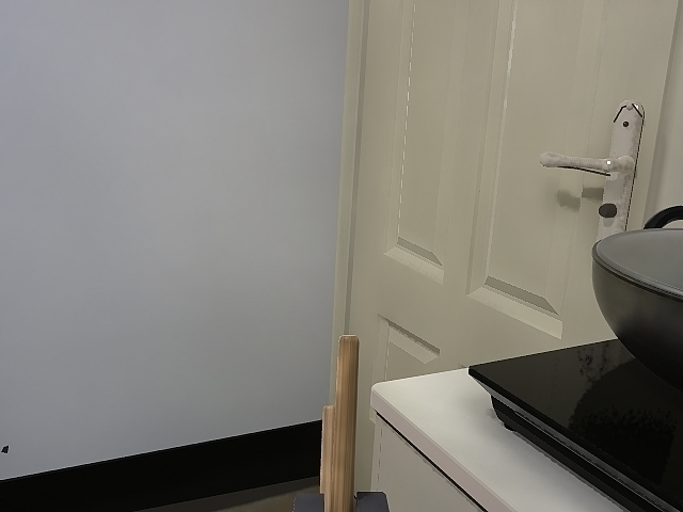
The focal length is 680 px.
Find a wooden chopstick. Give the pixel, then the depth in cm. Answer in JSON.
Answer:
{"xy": [340, 494], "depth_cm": 16.5}

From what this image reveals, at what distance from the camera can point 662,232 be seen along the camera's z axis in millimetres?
643

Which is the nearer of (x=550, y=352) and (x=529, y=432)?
(x=529, y=432)

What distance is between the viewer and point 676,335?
0.450 m

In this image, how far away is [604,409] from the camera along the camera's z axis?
496 mm

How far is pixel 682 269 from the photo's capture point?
1.606 feet

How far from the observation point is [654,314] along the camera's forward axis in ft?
1.520

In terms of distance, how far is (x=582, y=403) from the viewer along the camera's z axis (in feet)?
1.650

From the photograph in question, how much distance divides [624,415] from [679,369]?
0.052 metres

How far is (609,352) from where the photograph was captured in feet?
1.978

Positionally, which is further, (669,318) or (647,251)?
(647,251)

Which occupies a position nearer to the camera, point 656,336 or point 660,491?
point 660,491

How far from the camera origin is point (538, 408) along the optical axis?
0.493 meters

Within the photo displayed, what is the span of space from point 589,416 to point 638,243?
0.567 ft

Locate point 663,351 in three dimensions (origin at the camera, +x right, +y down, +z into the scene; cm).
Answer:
(22.3, 6.6, 46.8)

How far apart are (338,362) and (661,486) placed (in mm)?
322

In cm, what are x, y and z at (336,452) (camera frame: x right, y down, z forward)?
(-0.1, 4.8, 16.6)
